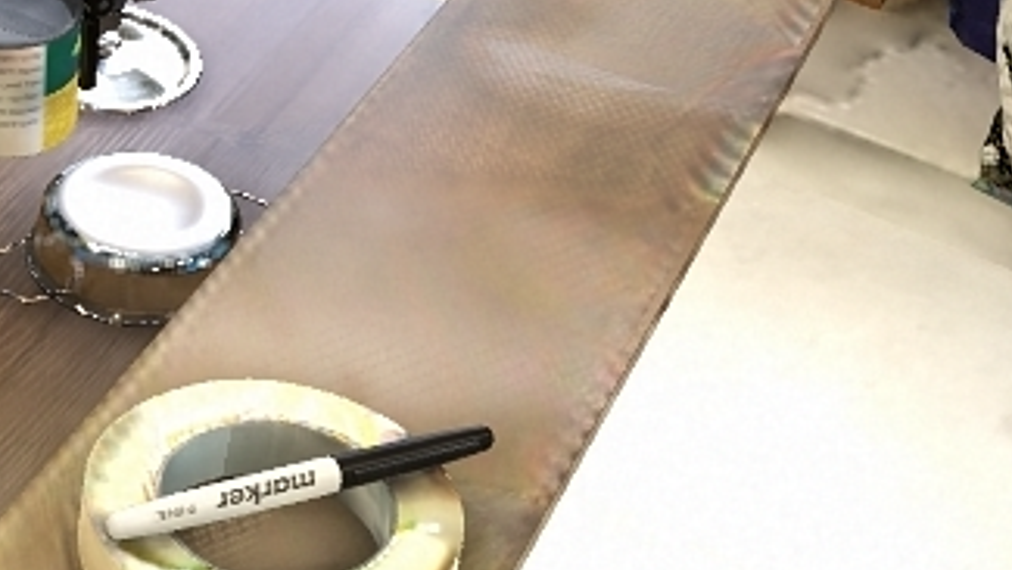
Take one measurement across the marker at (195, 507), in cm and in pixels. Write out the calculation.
Actual size: about 7.6 cm
Edge pixels: (109, 529), (339, 472)
Size in the image = sqrt((339 - 109)^2 + (529 - 472)^2) = 237 px
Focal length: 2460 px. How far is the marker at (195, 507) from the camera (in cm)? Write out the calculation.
Depth = focal length * actual size / size in the image = 2460 * 7.6 / 237 = 78.9 cm
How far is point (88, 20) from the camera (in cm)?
104.1
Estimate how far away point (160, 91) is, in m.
1.210
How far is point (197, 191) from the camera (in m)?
1.096
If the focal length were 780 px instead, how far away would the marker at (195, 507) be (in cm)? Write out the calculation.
Depth = focal length * actual size / size in the image = 780 * 7.6 / 237 = 25.0 cm
